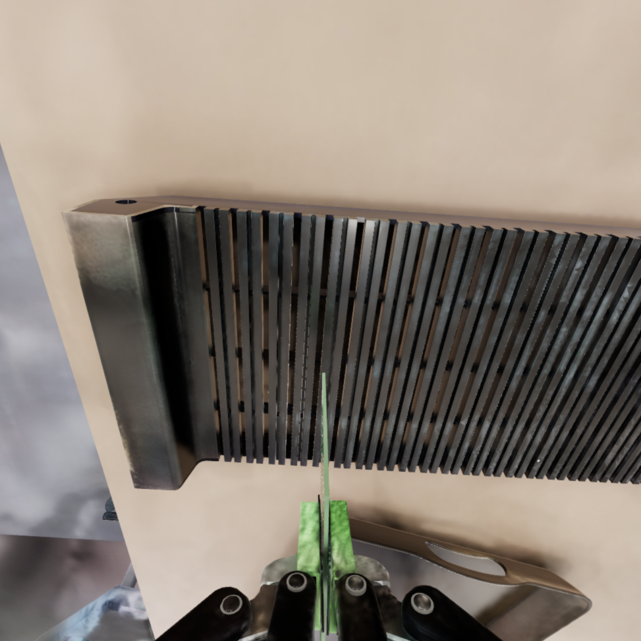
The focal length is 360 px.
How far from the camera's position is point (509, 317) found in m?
0.203

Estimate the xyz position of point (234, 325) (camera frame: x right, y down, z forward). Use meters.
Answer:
(-0.049, 0.003, 0.206)

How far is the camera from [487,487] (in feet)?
1.031

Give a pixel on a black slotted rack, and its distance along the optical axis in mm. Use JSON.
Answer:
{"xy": [539, 375], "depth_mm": 223}

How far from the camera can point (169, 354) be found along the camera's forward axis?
0.199 metres

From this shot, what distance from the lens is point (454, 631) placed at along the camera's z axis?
95 mm

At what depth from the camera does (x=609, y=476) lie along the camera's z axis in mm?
266

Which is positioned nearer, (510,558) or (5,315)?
(510,558)

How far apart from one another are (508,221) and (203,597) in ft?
1.569

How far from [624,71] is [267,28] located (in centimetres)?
16.7

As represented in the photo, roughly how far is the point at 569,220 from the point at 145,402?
25.7 centimetres

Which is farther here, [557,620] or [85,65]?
[557,620]

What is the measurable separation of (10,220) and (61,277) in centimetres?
119.5

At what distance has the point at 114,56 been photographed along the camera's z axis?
6.61 inches

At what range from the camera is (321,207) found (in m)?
0.197

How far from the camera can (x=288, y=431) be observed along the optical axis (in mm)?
283

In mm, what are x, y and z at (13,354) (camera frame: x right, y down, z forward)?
(-1123, 122, 1321)

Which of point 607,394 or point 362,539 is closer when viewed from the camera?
point 607,394
